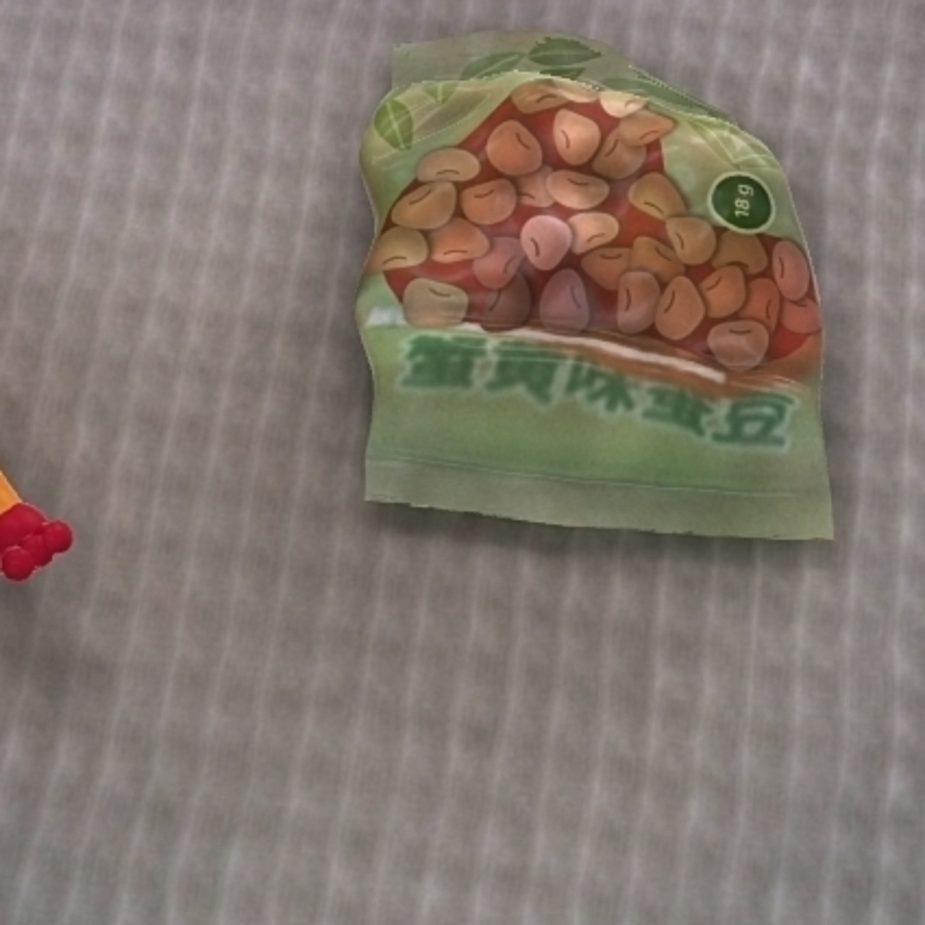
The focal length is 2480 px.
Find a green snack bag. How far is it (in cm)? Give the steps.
Pixel: (630, 375)
Endpoints: (357, 285), (815, 285)
Size in the image = 815 − 357 = 458 px
Real size ≈ 7.9 cm
Distance from the camera = focal length × real size / size in the image = 2480 × 7.9 / 458 = 42.8 cm
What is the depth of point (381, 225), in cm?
42.6
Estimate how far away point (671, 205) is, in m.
0.42
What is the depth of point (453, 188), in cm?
42.4
